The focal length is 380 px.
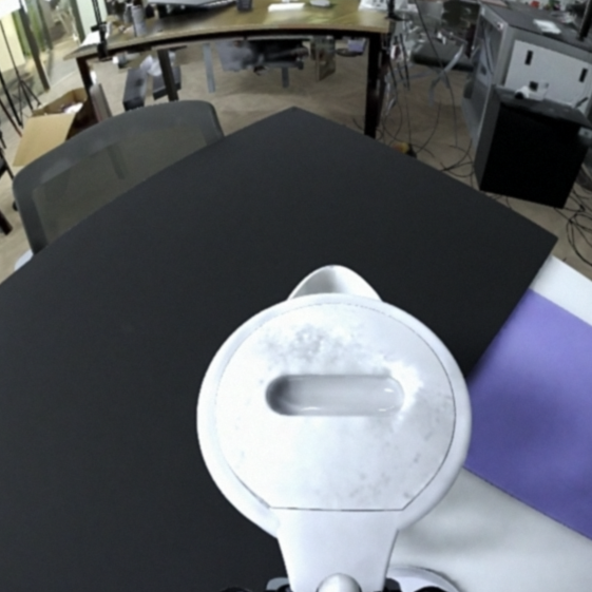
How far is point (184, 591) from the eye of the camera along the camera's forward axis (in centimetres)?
25.9

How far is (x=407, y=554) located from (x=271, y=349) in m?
0.258

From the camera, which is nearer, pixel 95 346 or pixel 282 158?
pixel 95 346

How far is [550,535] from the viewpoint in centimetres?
25.7

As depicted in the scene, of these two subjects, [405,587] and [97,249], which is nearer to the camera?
[405,587]

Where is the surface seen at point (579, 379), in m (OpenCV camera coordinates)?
(0.335, 0.100, 0.351)

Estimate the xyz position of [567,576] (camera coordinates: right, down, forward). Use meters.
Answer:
(0.256, 0.278, 0.226)

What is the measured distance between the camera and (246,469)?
13.8 centimetres

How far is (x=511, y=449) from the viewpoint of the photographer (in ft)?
1.046

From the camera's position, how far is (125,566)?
272 millimetres

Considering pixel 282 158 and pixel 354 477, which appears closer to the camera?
pixel 354 477

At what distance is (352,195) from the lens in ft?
1.827

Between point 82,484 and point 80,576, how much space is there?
0.100m

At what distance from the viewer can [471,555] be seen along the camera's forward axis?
0.264m

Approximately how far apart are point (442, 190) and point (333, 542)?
1.825ft

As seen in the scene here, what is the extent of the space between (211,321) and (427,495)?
0.346 meters

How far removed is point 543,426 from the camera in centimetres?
32.6
